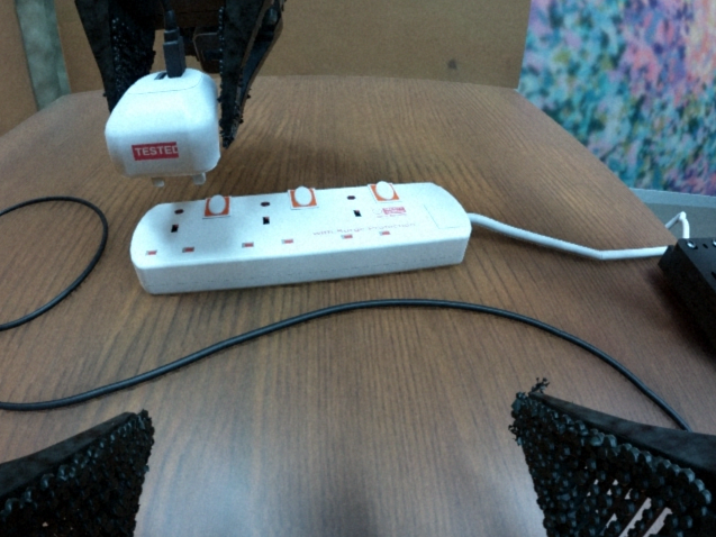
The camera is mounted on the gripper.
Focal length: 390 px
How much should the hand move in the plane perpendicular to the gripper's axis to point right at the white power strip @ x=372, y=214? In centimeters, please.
3.1 right, 2.1 up
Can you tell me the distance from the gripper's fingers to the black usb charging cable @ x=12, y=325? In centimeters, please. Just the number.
20.7
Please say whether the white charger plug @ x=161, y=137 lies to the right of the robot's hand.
No
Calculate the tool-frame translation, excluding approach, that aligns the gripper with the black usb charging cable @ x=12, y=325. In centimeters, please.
18.3 left, 3.1 down
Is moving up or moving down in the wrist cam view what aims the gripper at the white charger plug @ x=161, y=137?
up
